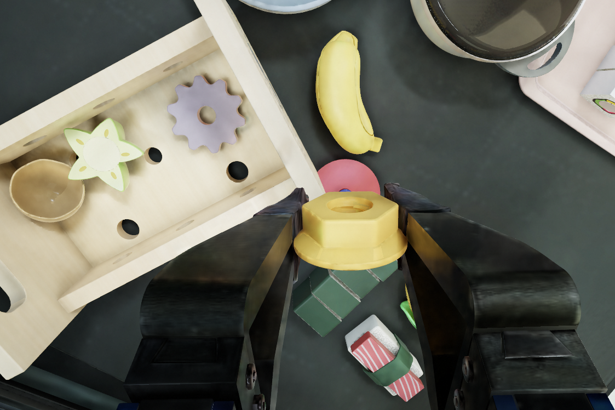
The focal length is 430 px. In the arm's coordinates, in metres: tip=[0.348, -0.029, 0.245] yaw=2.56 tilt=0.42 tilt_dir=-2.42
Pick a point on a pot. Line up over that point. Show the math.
Pot: pixel (518, 64)
Where the gripper would land: (311, 138)
Error right in the picture ≈ 0.143 m
Error up in the picture ≈ 0.052 m
Picture right, in the arm's axes = (cos(yaw), sin(yaw)) = (cos(2.56), sin(2.56)) = (-0.836, 0.549)
Picture up, in the arm's axes = (-sin(yaw), cos(yaw)) = (-0.549, -0.836)
Move = error right × picture right + error up × picture up = 0.143 × (-0.836, 0.549) + 0.052 × (-0.549, -0.836) = (-0.148, 0.035) m
Target = tip + move = (0.348, -0.029) + (-0.148, 0.035) = (0.200, 0.006) m
Distance to move = √((-0.148)² + 0.035²) = 0.152 m
Lined up before moving (within 0.02 m)? 0.152 ≥ 0.02, so no
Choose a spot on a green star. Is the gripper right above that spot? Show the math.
Green star: pixel (97, 154)
Where the gripper would land: (311, 138)
Error right in the picture ≈ -0.145 m
Error up in the picture ≈ -0.003 m
Picture right, in the arm's axes = (cos(yaw), sin(yaw)) = (cos(2.56), sin(2.56)) = (-0.836, 0.549)
Picture up, in the arm's axes = (-sin(yaw), cos(yaw)) = (-0.549, -0.836)
Move = error right × picture right + error up × picture up = -0.145 × (-0.836, 0.549) + (-0.003) × (-0.549, -0.836) = (0.123, -0.077) m
Target = tip + move = (0.348, -0.029) + (0.123, -0.077) = (0.471, -0.106) m
Distance to move = √(0.123² + (-0.077)²) = 0.145 m
Lined up (within 0.02 m)? 0.145 ≥ 0.02, so no
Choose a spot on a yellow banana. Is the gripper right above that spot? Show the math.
Yellow banana: pixel (345, 102)
Where the gripper would land: (311, 138)
Error right in the picture ≈ 0.023 m
Error up in the picture ≈ 0.028 m
Picture right, in the arm's axes = (cos(yaw), sin(yaw)) = (cos(2.56), sin(2.56)) = (-0.836, 0.549)
Picture up, in the arm's axes = (-sin(yaw), cos(yaw)) = (-0.549, -0.836)
Move = error right × picture right + error up × picture up = 0.023 × (-0.836, 0.549) + 0.028 × (-0.549, -0.836) = (-0.035, -0.011) m
Target = tip + move = (0.348, -0.029) + (-0.035, -0.011) = (0.313, -0.040) m
Distance to move = √((-0.035)² + (-0.011)²) = 0.037 m
Lined up (within 0.02 m)? 0.037 ≥ 0.02, so no
